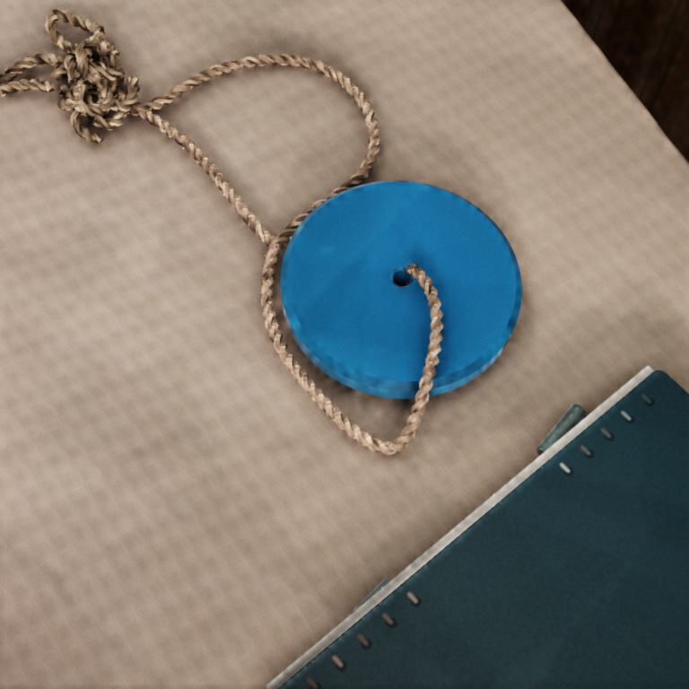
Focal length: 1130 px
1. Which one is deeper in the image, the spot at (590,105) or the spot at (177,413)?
The spot at (590,105).
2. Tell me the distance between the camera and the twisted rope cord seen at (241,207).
51.3 cm.
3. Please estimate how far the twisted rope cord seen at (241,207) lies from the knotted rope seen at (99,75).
9.2 cm.
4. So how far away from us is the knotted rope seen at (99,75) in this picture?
52.4 cm.
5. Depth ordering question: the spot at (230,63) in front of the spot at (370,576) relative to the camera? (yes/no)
No.
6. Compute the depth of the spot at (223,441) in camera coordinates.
46.7 cm.
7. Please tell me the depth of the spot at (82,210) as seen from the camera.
51.5 cm.
